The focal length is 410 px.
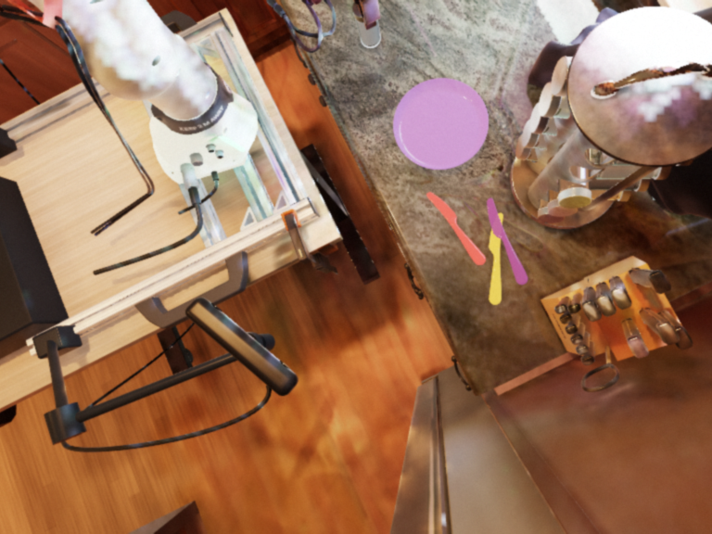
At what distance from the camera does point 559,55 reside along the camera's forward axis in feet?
2.249

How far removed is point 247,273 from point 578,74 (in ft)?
2.239

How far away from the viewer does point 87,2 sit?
0.487 m

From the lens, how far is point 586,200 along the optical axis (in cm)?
55.9

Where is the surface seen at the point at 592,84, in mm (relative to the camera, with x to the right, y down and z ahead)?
(265, -202, 432)

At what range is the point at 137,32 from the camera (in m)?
0.493

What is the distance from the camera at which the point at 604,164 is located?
0.484 meters

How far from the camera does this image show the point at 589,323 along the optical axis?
0.605 m

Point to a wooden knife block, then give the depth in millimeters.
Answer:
[617,303], 431 millimeters

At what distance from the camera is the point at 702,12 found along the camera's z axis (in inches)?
20.53

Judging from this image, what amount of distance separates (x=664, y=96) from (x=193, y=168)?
0.788 meters

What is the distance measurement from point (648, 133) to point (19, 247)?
113.9cm

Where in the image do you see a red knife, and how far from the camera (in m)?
(473, 248), 0.762 m

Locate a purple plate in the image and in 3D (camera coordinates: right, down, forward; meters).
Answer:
(440, 123), at (0.174, -0.286, 0.804)

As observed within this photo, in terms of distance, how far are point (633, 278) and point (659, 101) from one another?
215 millimetres

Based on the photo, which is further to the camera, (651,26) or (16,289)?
(16,289)

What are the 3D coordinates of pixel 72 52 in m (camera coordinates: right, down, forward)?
(-0.315, -0.242, 0.491)

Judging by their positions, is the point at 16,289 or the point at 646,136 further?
the point at 16,289

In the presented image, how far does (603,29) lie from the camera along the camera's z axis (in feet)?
1.437

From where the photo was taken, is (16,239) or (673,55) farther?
(16,239)

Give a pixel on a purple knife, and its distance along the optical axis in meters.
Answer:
(511, 254), 0.745 meters
